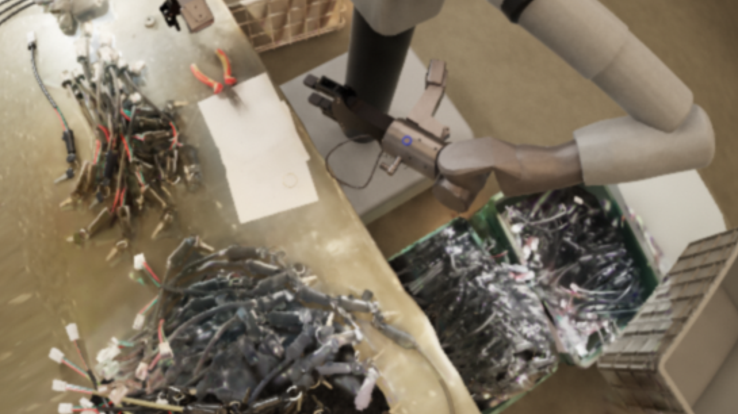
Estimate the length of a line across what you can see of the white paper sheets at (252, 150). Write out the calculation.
Real span ≈ 14.9 cm
Opposite edges: (222, 161), (297, 134)
Span in the image = √((297 − 222)² + (161 − 134)²) = 80 px
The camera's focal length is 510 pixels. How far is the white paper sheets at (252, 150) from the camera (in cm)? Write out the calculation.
Depth = focal length × real span / span in the image = 510 × 14.9 / 80 = 95.0 cm
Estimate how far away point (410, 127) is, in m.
0.690
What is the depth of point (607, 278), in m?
1.422
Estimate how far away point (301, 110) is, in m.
1.471
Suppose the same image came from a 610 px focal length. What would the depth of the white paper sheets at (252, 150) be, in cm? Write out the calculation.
Depth = focal length × real span / span in the image = 610 × 14.9 / 80 = 113.6 cm
